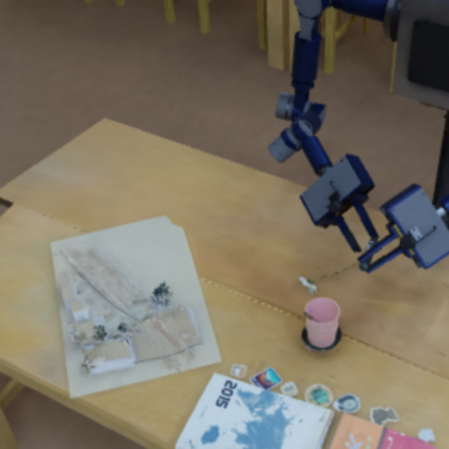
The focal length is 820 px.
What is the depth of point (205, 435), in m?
1.74
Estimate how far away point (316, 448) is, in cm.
170.0
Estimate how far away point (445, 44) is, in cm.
180.6
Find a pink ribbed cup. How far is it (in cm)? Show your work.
Position in the image: (320, 306)
Edge pixels: (322, 297), (322, 347)
Size in pixels = 347 − 297 = 50 px
Actual size ≈ 11.6 cm
Distance = focal length × actual size ÷ size in pixels = 820 × 11.6 ÷ 50 = 190.2 cm
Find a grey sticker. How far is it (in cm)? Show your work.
Position in the image: (379, 414)
Edge pixels: (370, 416), (398, 416)
Size in pixels = 398 − 370 = 28 px
Actual size ≈ 6.0 cm
Distance = focal length × actual size ÷ size in pixels = 820 × 6.0 ÷ 28 = 175.7 cm
